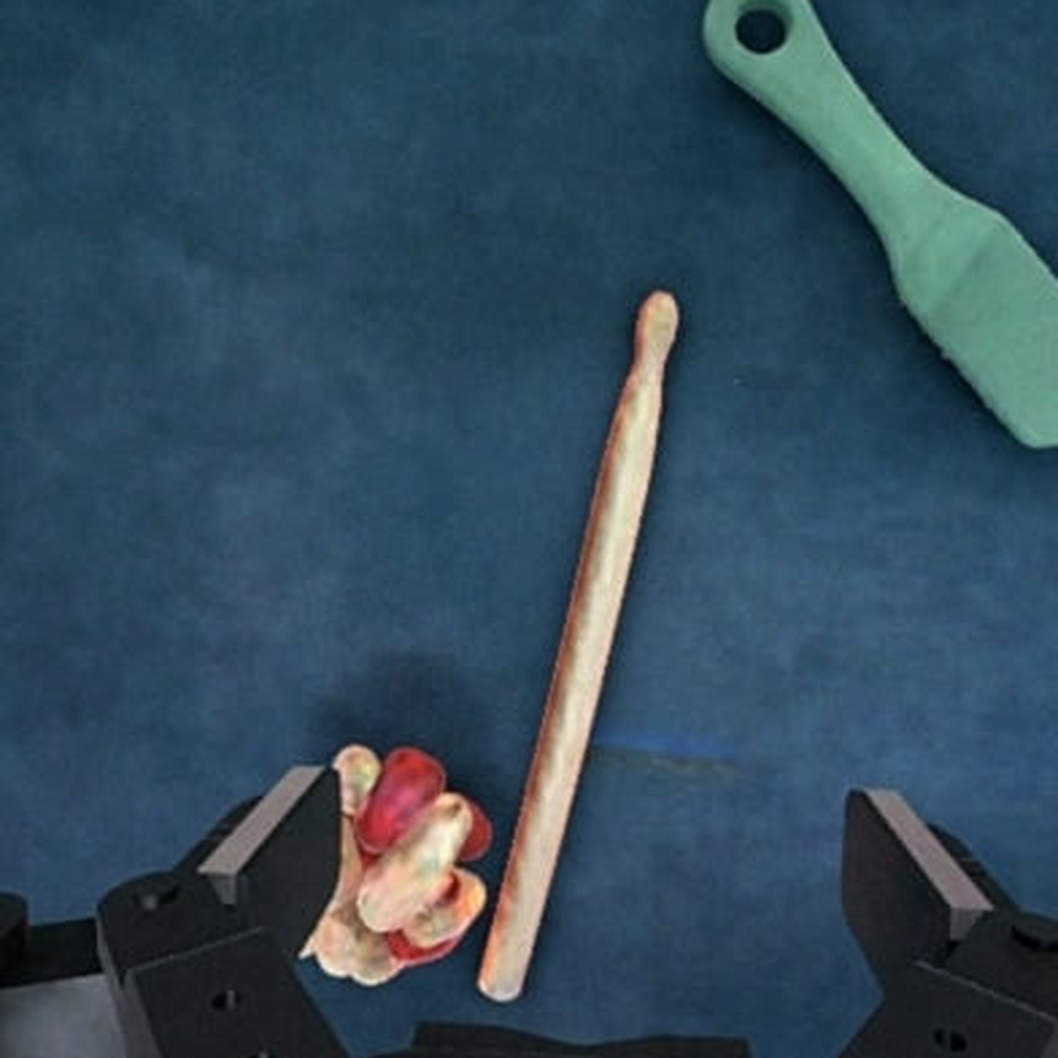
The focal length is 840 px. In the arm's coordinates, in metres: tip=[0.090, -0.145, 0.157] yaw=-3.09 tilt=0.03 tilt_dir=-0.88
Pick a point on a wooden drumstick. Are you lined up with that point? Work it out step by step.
Wooden drumstick: pixel (608, 587)
Where the gripper would land: (601, 649)
Offset right in the picture ≈ 0.002 m
Offset up in the picture ≈ 0.020 m
Picture right, in the arm's axes = (cos(yaw), sin(yaw)) = (cos(-3.09), sin(-3.09)) = (-0.999, -0.052)
Picture up, in the arm's axes = (-sin(yaw), cos(yaw)) = (0.052, -0.999)
Move = offset right * picture right + offset up * picture up = 0.002 * (-0.999, -0.052) + 0.020 * (0.052, -0.999) = (-0.001, -0.020) m
New position = tip + move = (0.090, -0.145) + (-0.001, -0.020) = (0.089, -0.165) m
Length of the move = sqrt((-0.001)^2 + (-0.020)^2) = 0.02002 m
Lined up (within 0.02 m)? 0.02002 >= 0.02, so no
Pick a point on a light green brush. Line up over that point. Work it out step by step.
Light green brush: pixel (978, 311)
Where the gripper would land: (601, 649)
Offset right in the picture ≈ 0.109 m
Offset up in the picture ≈ 0.107 m
Picture right, in the arm's axes = (cos(yaw), sin(yaw)) = (cos(-3.09), sin(-3.09)) = (-0.999, -0.052)
Picture up, in the arm's axes = (-sin(yaw), cos(yaw)) = (0.052, -0.999)
Move = offset right * picture right + offset up * picture up = 0.109 * (-0.999, -0.052) + 0.107 * (0.052, -0.999) = (-0.103, -0.113) m
New position = tip + move = (0.090, -0.145) + (-0.103, -0.113) = (-0.013, -0.258) m
Length of the move = sqrt((-0.103)^2 + (-0.113)^2) = 0.153 m
Lined up already (within 0.02 m)? 0.153 >= 0.02, so no
